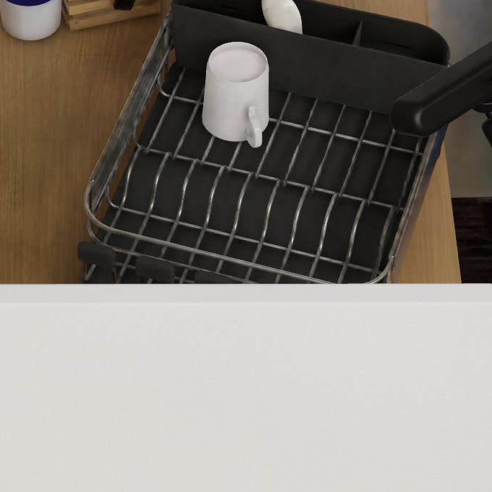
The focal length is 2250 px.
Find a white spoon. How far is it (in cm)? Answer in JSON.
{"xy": [274, 8], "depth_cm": 236.2}
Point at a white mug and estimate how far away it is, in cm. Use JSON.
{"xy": [235, 119], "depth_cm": 237.7}
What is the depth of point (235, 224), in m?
2.310
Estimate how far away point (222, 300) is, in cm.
151.7
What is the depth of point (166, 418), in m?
1.610
